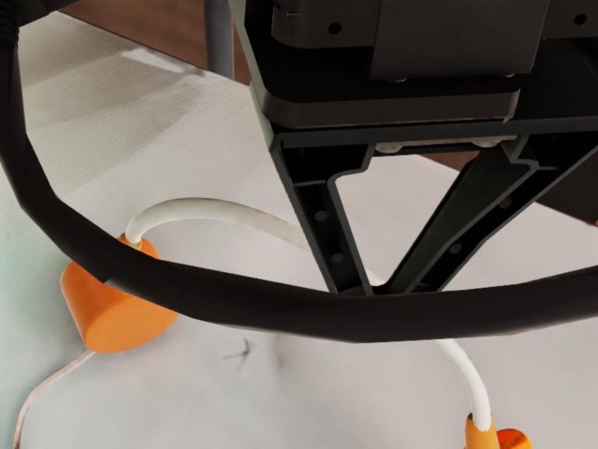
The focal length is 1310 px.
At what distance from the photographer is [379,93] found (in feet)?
0.75

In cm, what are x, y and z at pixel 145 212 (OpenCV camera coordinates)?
(-5.2, -0.4, 44.1)

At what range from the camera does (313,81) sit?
0.23 meters

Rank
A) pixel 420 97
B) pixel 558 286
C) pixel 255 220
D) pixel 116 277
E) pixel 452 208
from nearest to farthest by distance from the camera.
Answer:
pixel 558 286
pixel 116 277
pixel 420 97
pixel 452 208
pixel 255 220

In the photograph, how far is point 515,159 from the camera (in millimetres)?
247

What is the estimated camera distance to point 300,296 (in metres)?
0.15

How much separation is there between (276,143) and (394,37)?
0.090 feet

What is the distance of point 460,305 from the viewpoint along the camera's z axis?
0.478 ft

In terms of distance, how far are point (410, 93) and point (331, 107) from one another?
15mm

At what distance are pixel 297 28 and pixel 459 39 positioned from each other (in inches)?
1.16

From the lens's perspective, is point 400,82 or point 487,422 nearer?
point 400,82

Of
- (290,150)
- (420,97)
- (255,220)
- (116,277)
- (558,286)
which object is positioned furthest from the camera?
(255,220)

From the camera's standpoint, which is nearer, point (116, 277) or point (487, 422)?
point (116, 277)

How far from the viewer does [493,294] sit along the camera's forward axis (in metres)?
0.14

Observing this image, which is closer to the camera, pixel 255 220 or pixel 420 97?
pixel 420 97

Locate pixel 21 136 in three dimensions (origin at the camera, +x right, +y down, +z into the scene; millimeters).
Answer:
(-43, -14, 203)

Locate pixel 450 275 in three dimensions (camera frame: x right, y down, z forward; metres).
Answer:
(0.033, 0.011, 0.285)

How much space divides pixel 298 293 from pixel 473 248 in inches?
5.14

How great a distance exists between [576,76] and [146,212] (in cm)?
22.0

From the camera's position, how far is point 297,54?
0.771 feet

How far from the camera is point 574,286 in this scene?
14.2cm

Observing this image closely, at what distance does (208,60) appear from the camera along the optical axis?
1.26 metres
